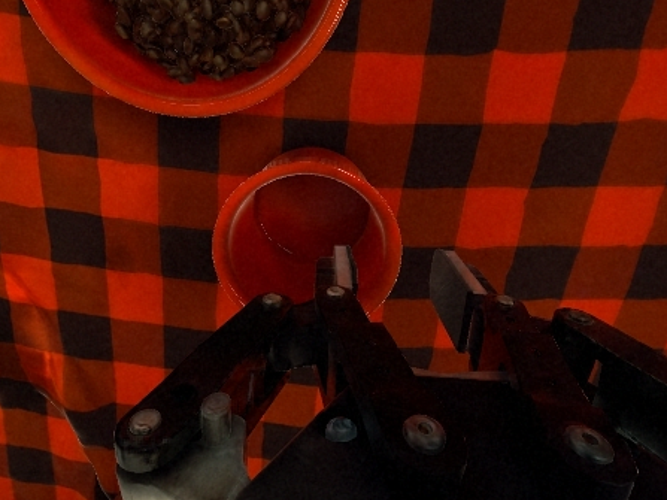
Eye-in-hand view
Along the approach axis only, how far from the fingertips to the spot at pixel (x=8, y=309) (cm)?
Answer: The spot at pixel (x=8, y=309) is 11.4 cm ahead.
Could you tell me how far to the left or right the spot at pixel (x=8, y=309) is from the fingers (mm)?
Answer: That's 264 mm to the left.
